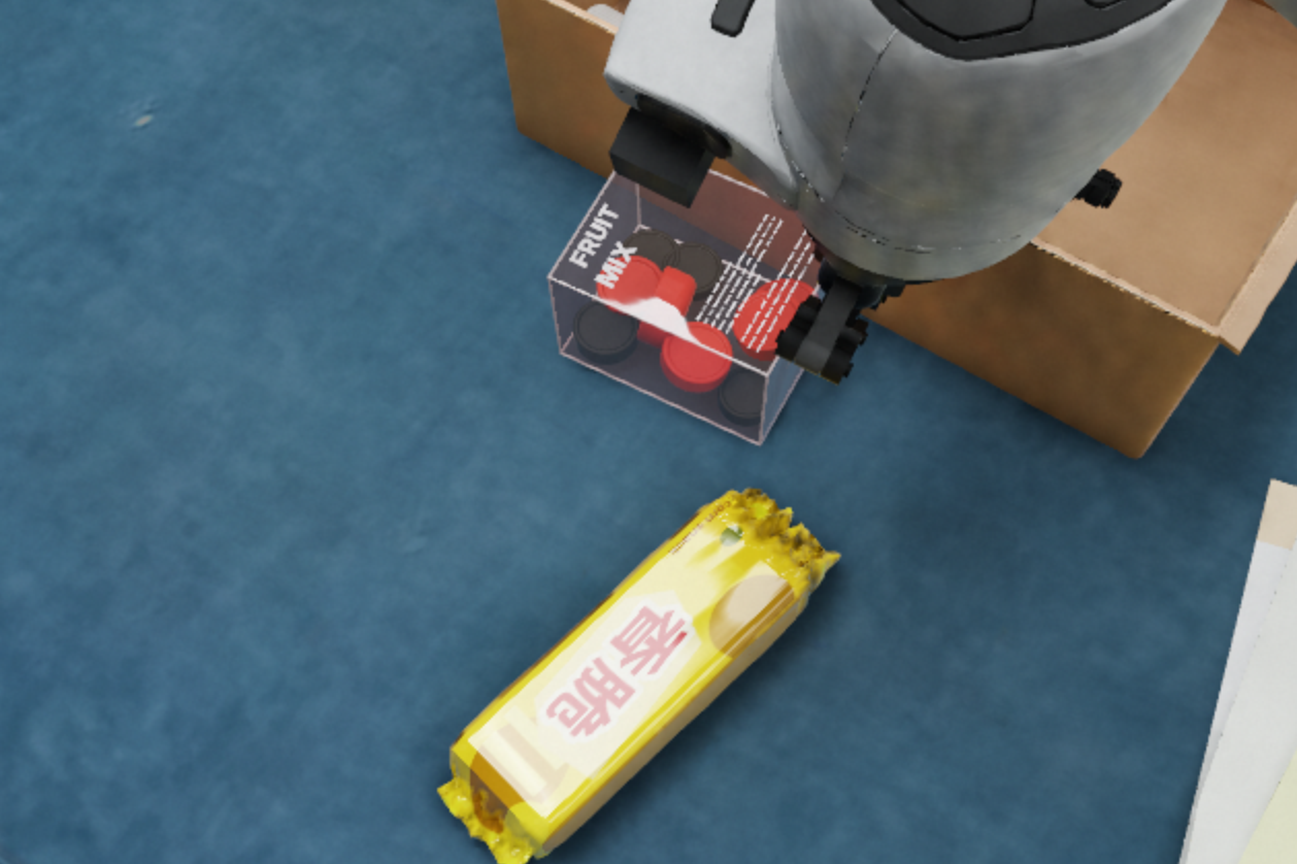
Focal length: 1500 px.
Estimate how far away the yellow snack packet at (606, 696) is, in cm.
66.9
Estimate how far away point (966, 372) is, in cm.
71.2
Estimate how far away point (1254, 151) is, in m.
0.73
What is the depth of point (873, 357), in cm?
71.8
